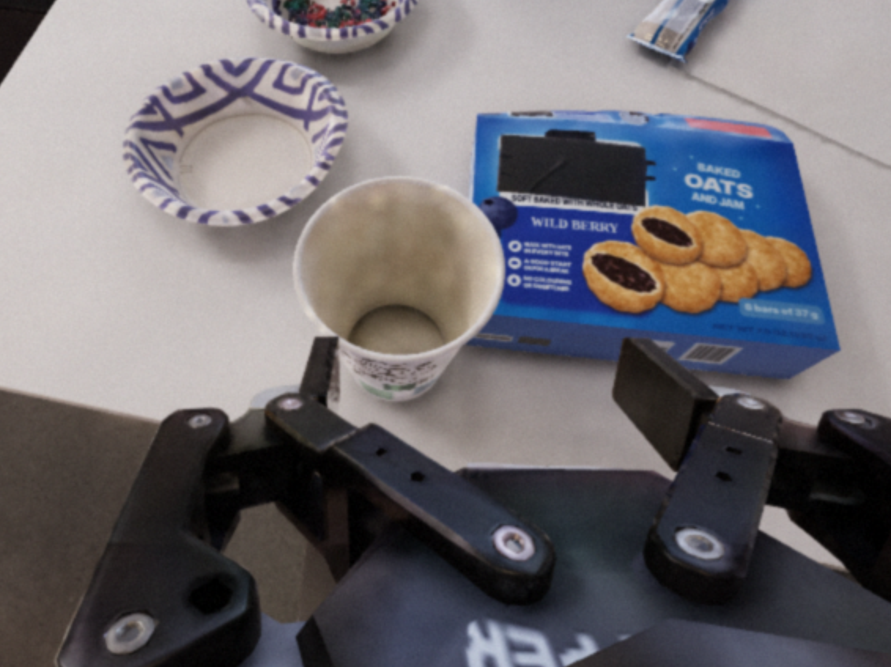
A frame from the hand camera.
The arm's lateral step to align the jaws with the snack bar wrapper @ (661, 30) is 19.4 centimetres to the right.
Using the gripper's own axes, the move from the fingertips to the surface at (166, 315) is 16.8 centimetres to the left, 5.2 centimetres down and 15.9 centimetres forward.
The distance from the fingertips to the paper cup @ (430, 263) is 11.4 centimetres.
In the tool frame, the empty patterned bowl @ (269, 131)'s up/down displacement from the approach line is 5.7 centimetres up.
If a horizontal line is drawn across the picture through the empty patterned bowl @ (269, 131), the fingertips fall below it.
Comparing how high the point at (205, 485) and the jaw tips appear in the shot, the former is lower.
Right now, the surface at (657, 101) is 34.4 centimetres from the gripper tips.
